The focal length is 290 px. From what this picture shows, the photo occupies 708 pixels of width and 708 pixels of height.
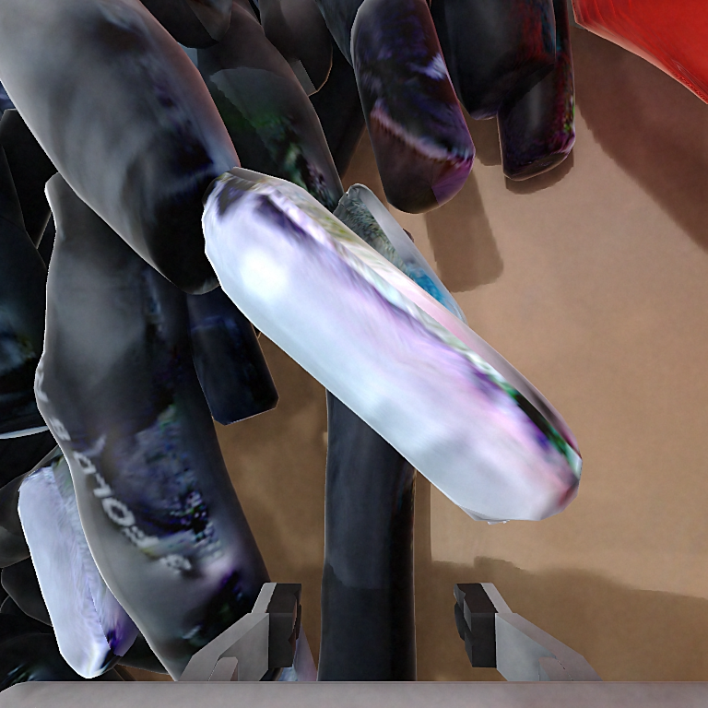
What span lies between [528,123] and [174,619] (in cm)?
24.5

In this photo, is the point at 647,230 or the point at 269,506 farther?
the point at 269,506

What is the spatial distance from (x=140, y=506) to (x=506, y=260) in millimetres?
193

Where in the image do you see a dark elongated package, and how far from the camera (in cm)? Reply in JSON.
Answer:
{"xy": [408, 123], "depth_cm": 8.7}

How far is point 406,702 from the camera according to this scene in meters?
0.064

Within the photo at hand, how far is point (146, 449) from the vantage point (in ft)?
0.345

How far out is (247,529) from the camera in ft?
0.429

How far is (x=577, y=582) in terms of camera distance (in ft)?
0.427

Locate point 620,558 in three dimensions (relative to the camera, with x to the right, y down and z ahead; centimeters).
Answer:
(11.5, 8.8, 12.5)

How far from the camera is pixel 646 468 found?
124 mm

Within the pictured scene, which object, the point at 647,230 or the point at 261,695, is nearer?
the point at 261,695

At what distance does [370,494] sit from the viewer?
127 mm

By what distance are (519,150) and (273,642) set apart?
0.221 metres

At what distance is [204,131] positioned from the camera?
6.6 cm

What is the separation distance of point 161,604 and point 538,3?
0.264 metres

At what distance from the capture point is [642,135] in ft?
0.437

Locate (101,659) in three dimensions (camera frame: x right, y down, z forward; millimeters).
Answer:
(-94, 114, 108)
